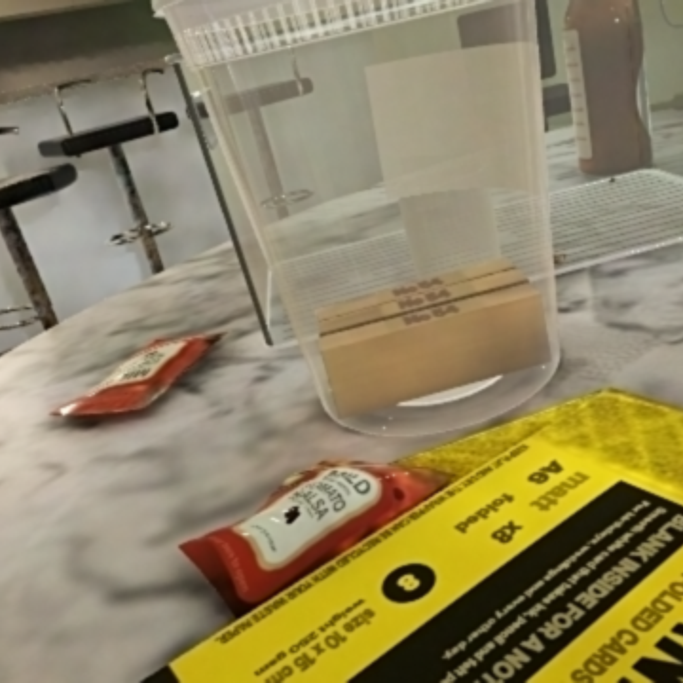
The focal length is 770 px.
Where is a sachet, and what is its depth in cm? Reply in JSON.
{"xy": [306, 528], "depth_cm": 19.1}
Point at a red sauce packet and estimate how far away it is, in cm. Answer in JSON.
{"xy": [137, 370], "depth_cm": 32.3}
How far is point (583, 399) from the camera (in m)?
0.239
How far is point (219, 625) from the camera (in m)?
0.181
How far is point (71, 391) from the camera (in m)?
0.344
